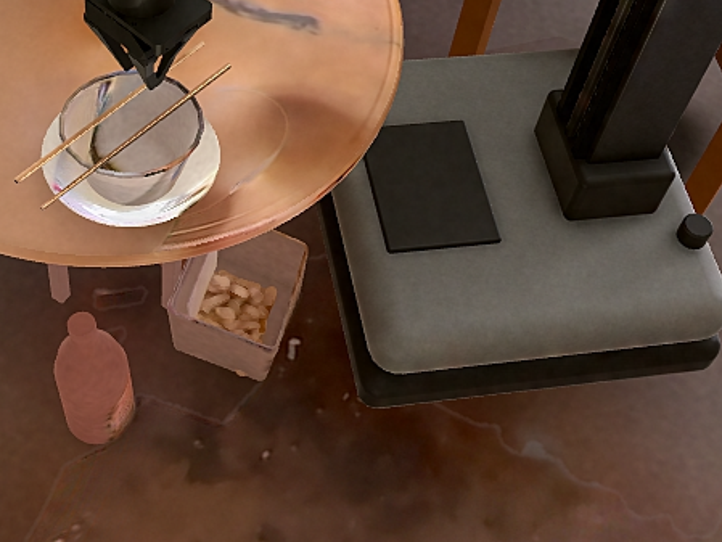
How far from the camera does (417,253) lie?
158.9cm

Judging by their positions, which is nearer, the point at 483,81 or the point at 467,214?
the point at 467,214

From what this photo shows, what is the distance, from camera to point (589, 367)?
5.398 ft

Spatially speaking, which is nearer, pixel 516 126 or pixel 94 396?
pixel 94 396

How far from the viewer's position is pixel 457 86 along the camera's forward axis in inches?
68.92

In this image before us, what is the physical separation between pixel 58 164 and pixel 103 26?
0.217 meters

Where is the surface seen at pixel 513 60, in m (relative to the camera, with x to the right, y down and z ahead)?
(0.215, -0.297, 1.792)

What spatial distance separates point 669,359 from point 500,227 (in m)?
0.283

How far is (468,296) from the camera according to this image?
5.130 ft

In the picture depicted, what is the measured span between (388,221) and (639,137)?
323 millimetres

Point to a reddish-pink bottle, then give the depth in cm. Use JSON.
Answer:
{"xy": [108, 393], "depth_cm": 151.2}

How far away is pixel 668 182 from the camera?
1610 mm

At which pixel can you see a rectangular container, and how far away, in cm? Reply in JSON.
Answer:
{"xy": [275, 267], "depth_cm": 175.1}

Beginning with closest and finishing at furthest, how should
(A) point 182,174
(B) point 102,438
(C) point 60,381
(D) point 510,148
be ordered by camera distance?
(A) point 182,174 < (C) point 60,381 < (B) point 102,438 < (D) point 510,148

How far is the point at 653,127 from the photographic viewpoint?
1553mm

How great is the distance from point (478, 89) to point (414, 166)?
0.177 m

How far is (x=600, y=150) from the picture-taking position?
1571 mm

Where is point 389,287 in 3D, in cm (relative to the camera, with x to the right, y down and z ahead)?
(3.5, 2.0, 155.8)

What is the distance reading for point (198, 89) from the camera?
1178 mm
